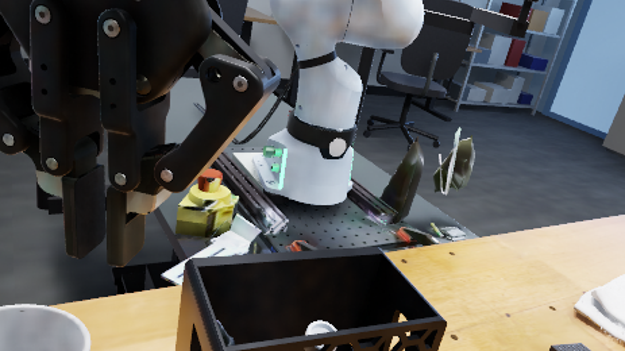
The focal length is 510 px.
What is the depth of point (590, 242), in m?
0.78
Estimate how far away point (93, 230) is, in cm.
22.7
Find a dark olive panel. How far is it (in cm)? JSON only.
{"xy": [411, 174], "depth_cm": 95.0}
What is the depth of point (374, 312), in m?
0.35
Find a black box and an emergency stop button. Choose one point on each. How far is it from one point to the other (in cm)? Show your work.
Black box: at (263, 335), depth ≈ 33.2 cm
Emergency stop button: at (218, 204), depth ≈ 81.8 cm
Offset in the image plane ≈ 14.6 cm
Depth offset = 81.8 - 33.2 = 48.6 cm
Straight-line distance = √(offset in the image plane² + depth offset²) = √(14.6² + 48.6²) = 50.7 cm
